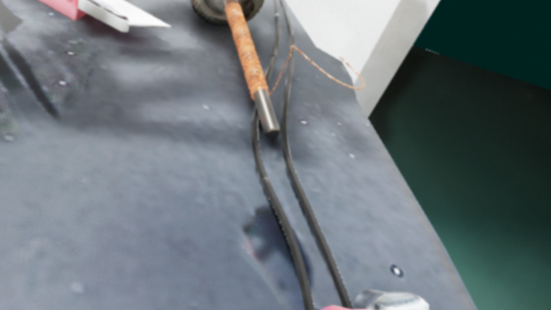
**Question:** Camera-to-surface at (311, 30) range? Measure in metres. Leave out the unit.
**Answer:** 1.320

**Question:** How far away does the surface at (304, 306) sit from the point where this was shot? Measure in metres. Leave out the unit.
**Answer:** 0.126

**Question:** At what distance from the camera does the surface at (336, 2) appear? Measure in metres. Leave out the unit.
**Answer:** 1.192

**Question:** Depth estimate for the surface at (339, 297), please. Measure in metres. Leave out the unit.
**Answer:** 0.134

**Question:** What's the camera depth reading for the surface at (289, 68)? Measure in metres. Leave out the unit.
**Answer:** 0.248

**Question:** Depth check: which is nearer the camera, the surface at (407, 42) or the surface at (271, 74)?
**Answer:** surface at (271, 74)

**Question:** Tell me how far it is between the surface at (407, 42) and the surface at (311, 30). Measure in metres. Leave out the unit.
**Answer:** 0.392

**Question:** Give me the direct distance from the surface at (271, 74) to the surface at (336, 2). Measure in metres. Leave out the unit.
**Answer:** 1.047

